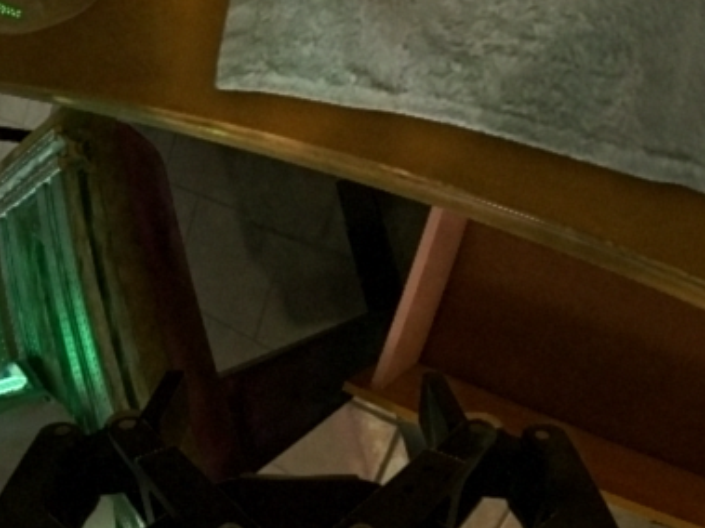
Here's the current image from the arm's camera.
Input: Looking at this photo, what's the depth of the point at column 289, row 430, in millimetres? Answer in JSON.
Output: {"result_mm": 483}
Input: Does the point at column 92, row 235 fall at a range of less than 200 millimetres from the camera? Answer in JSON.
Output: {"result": false}
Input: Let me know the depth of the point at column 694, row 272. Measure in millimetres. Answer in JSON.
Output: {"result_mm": 117}
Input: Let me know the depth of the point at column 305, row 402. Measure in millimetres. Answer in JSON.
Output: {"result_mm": 529}
